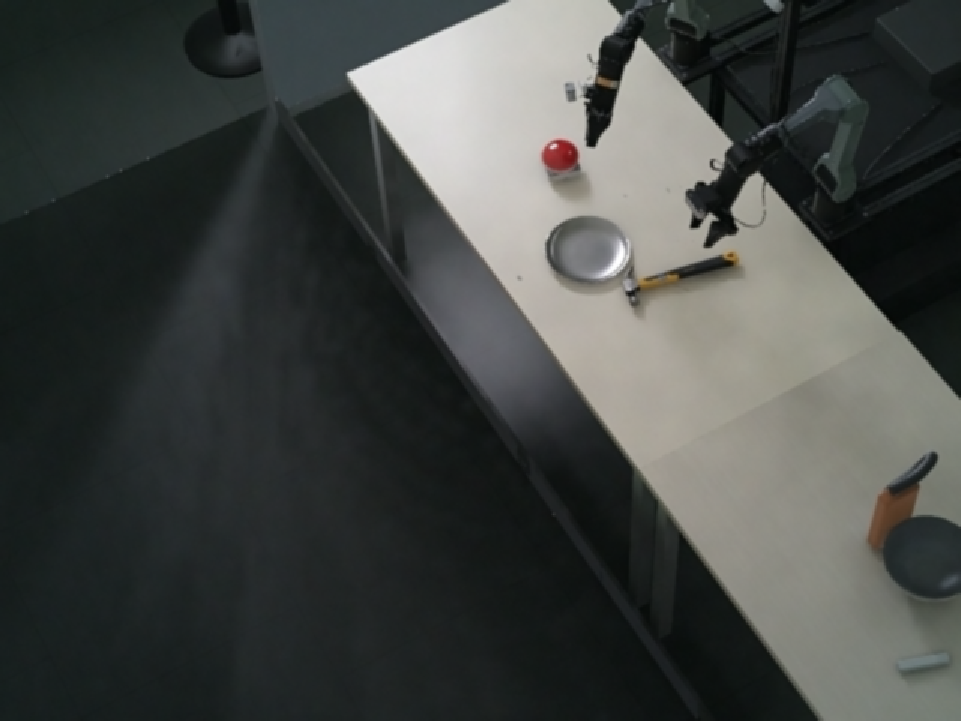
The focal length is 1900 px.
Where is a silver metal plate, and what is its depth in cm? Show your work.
Location: (566, 250)
Edge pixels: (545, 250), (629, 250)
Apparent span = 629 − 545 = 84 px
Physical span ≈ 19.7 cm
Depth = focal length × physical span ÷ apparent span = 1900 × 19.7 ÷ 84 = 445.6 cm
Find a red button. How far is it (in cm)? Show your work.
Location: (568, 155)
Edge pixels: (555, 139), (564, 177)
Apparent span = √((564 − 555)² + (177 − 139)²) = 39 px
Physical span ≈ 9.2 cm
Depth = focal length × physical span ÷ apparent span = 1900 × 9.2 ÷ 39 = 448.2 cm
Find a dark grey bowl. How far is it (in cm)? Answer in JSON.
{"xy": [934, 562], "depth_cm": 397.5}
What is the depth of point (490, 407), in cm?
504.9
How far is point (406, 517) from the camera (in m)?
4.967
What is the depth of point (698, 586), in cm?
481.5
